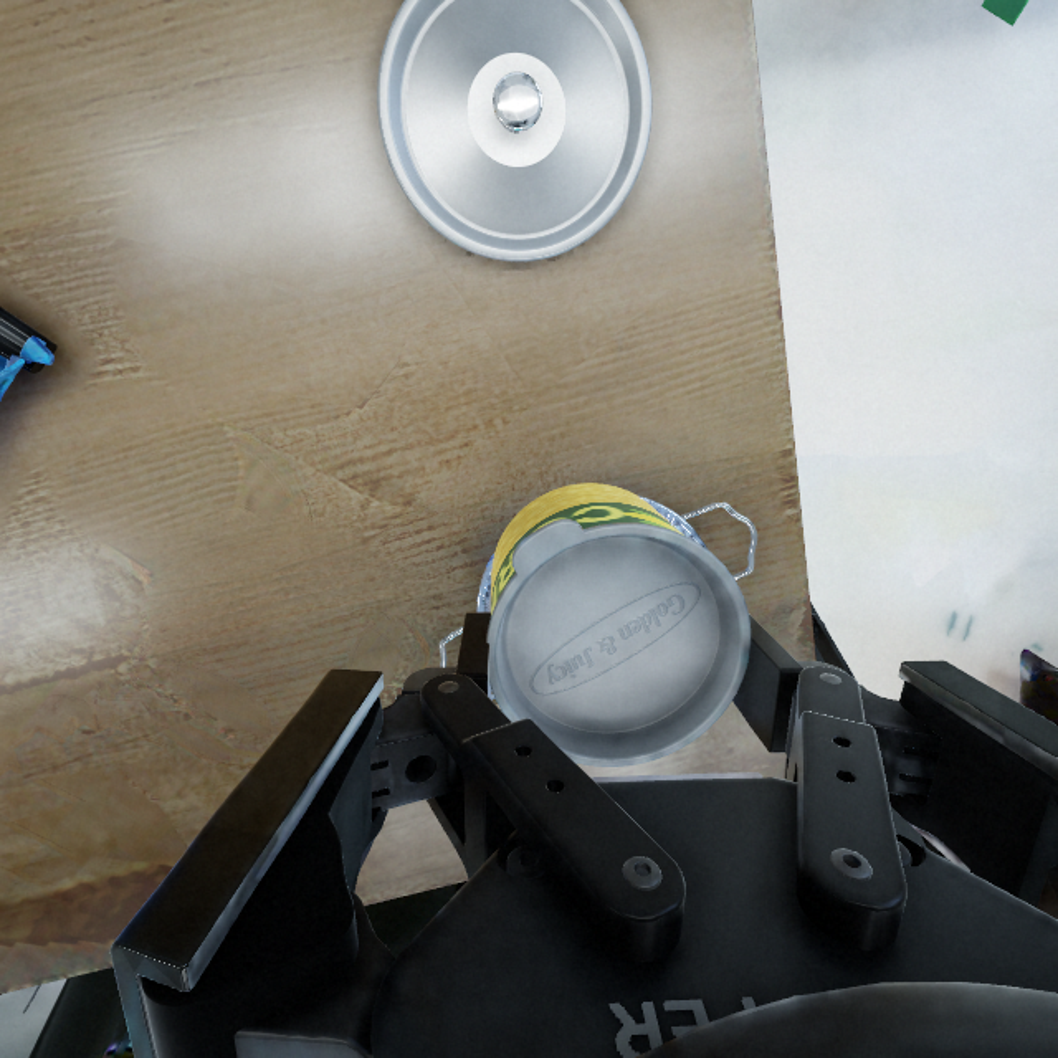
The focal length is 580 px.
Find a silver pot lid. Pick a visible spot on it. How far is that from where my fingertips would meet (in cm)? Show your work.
Where the fingertips would meet: pixel (600, 628), depth ≈ 17.0 cm
Silver pot lid: pixel (521, 156), depth ≈ 21.1 cm
Ahead = object depth - fingertip depth = 21.1 - 17.0 = 4.1 cm
Right of the fingertips ≈ -2.4 cm
Down from the fingertips ≈ -16.5 cm
Straight-line distance = √(ahead² + right² + down²) = √(4.1² + (-2.4)² + (-16.5)²) = 17.2 cm
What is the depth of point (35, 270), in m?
0.21
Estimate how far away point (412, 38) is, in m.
0.20
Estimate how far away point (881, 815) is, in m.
0.08
